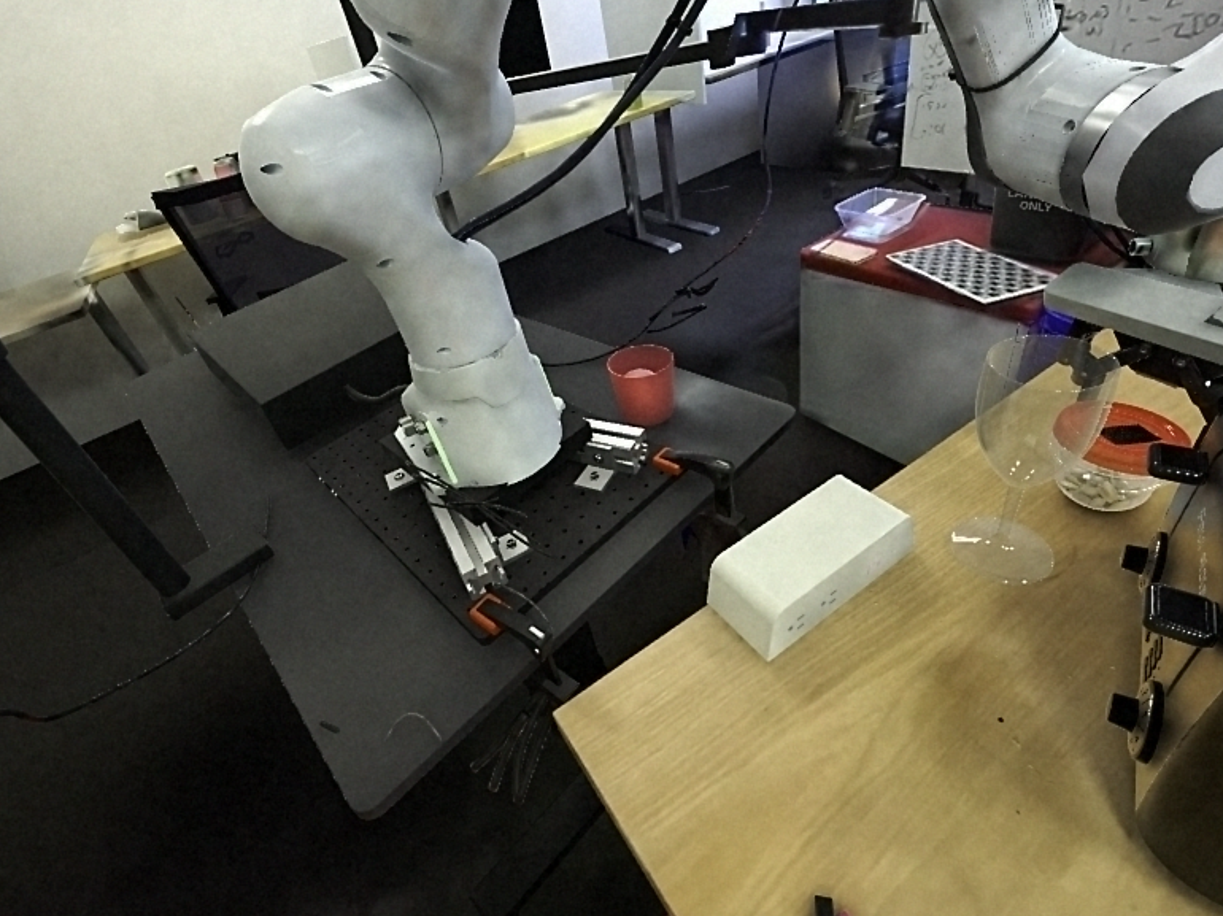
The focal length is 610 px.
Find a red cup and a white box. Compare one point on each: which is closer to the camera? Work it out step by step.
Red cup: at (642, 407), depth ≈ 75.9 cm
White box: at (802, 559), depth ≈ 53.2 cm
Compare the depths: 53.2 < 75.9
Answer: white box
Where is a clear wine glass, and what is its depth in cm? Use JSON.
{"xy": [1028, 391], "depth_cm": 43.4}
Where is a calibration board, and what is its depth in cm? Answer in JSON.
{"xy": [977, 272], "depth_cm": 126.1}
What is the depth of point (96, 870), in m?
1.25
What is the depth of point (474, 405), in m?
0.60
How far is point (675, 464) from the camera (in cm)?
67.6
